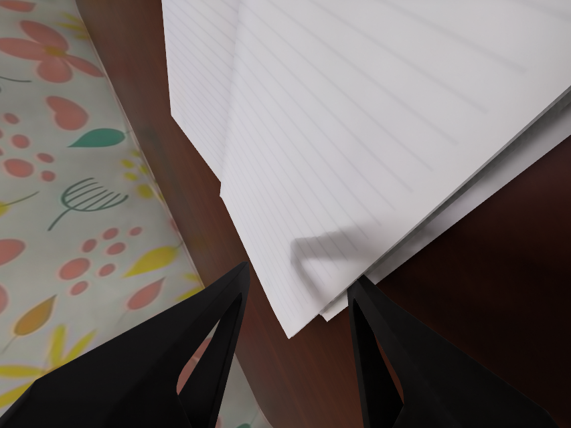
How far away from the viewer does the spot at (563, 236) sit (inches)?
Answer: Roughly 2.5 inches.
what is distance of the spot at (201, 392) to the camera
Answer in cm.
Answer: It's about 8.4 centimeters away.
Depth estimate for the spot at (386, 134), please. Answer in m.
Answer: It's 0.065 meters away.
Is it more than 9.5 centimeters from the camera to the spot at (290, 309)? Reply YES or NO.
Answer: YES
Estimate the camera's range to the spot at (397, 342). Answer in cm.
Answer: Close to 5.7 centimeters.
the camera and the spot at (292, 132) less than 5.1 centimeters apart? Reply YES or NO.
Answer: NO
